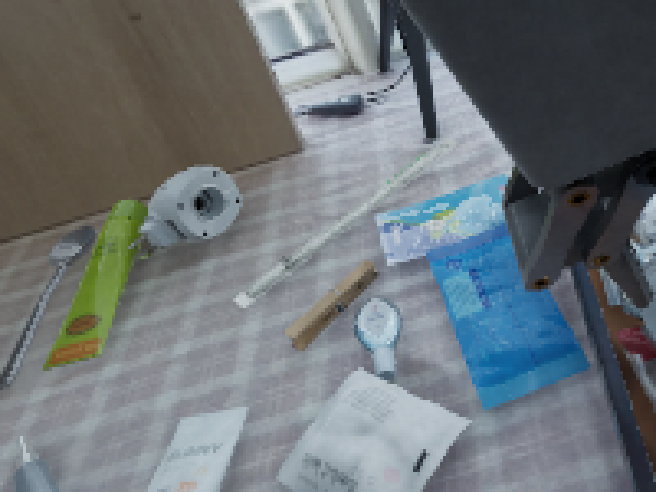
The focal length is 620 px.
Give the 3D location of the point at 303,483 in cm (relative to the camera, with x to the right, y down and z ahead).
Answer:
(-0.1, 11.7, 34.0)

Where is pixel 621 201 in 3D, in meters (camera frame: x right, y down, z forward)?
(0.079, -0.011, 0.148)

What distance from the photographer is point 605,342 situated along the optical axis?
0.270 m

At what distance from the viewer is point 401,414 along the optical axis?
0.330 meters

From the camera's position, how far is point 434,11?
0.093 metres

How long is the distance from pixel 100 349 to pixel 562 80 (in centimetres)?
45.4

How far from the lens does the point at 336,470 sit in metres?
0.321

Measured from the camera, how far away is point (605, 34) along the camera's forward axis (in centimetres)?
9.6

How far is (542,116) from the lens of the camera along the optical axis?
11.4 centimetres

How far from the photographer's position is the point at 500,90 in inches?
4.24

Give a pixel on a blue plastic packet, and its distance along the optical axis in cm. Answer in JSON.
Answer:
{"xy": [506, 369], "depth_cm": 33.6}

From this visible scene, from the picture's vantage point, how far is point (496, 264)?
0.389 meters

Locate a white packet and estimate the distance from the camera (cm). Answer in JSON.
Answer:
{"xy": [342, 457], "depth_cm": 32.1}
